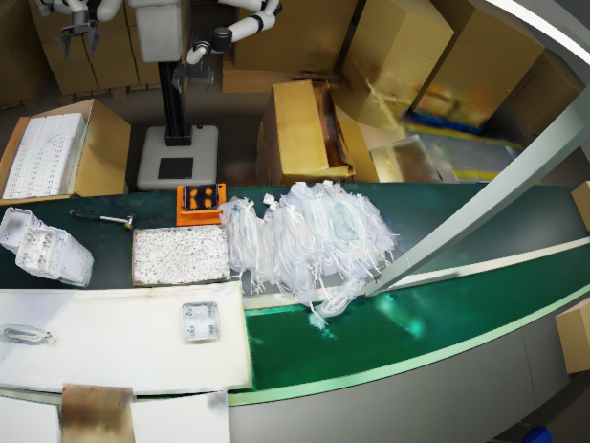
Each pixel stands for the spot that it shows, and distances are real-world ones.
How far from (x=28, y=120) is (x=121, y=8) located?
0.99 m

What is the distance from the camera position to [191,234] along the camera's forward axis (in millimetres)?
949

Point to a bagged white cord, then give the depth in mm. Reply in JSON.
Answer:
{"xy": [251, 235], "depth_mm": 886}

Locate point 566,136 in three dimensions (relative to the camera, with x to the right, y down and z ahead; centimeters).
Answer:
(36.7, -11.5, 29.9)

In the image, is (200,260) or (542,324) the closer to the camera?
(200,260)

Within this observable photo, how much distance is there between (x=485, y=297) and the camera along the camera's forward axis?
107.7 centimetres

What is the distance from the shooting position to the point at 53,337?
67.9 cm

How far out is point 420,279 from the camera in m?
1.04

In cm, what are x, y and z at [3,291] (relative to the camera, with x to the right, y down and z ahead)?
(-97.1, 23.2, 70.0)

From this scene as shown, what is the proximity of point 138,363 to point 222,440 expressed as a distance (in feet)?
1.03

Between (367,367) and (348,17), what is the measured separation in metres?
2.25

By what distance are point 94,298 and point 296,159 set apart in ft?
2.88

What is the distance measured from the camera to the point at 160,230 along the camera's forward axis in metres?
0.93

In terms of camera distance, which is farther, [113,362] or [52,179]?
[52,179]

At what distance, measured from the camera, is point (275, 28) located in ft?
6.61

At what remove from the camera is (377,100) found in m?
2.21

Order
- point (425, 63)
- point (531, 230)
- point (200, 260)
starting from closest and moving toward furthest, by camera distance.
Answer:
point (200, 260), point (531, 230), point (425, 63)

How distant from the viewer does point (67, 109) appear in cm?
114.2
